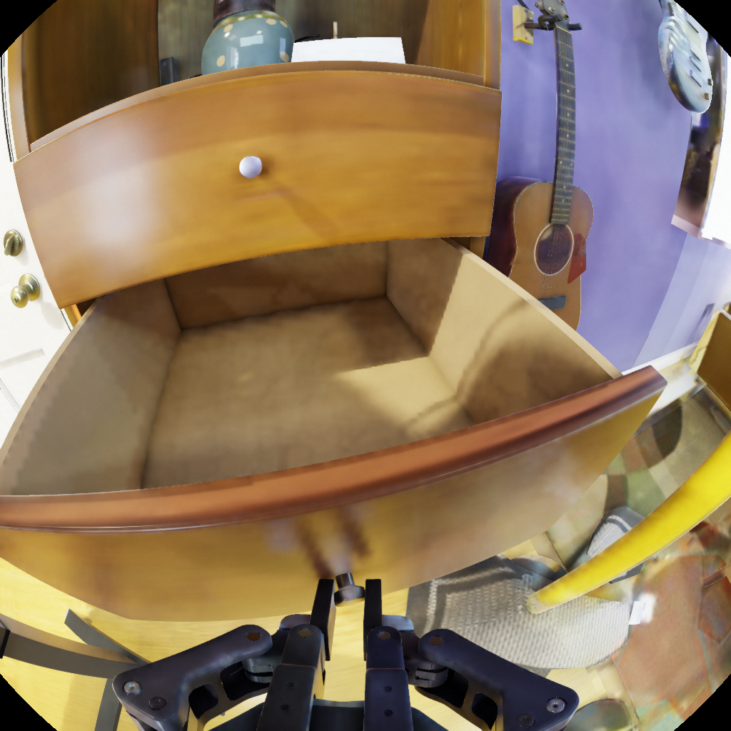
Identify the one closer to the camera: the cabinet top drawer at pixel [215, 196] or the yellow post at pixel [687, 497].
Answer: the cabinet top drawer
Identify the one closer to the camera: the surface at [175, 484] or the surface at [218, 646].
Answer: the surface at [218, 646]
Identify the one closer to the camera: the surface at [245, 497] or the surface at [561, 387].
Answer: the surface at [245, 497]
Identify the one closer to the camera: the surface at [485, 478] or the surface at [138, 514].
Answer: the surface at [138, 514]
